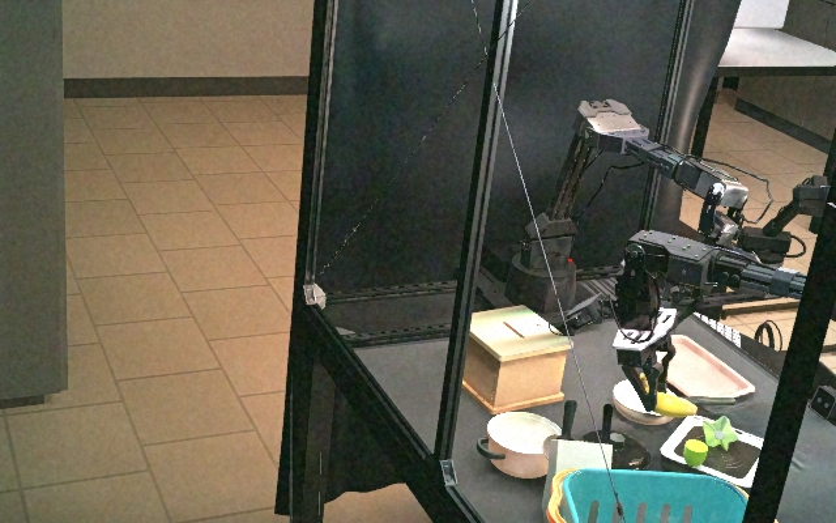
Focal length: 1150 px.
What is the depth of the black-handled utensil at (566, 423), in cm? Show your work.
Physical span ≈ 5.5 cm
Edge pixels: (565, 440), (568, 400)
Span in pixels = √((568 - 565)² + (440 - 400)²) = 40 px
Distance from the camera = focal length × physical span / span in pixels = 1150 × 5.5 / 40 = 158.1 cm
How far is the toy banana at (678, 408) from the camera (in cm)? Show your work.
Physical span ≈ 5.8 cm
Edge pixels: (657, 402), (696, 413)
Span in pixels = √((696 - 657)² + (413 - 402)²) = 41 px
Distance from the camera = focal length × physical span / span in pixels = 1150 × 5.8 / 41 = 162.7 cm
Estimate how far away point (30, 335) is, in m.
3.028
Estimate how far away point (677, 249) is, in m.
1.463
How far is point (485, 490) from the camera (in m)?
1.678
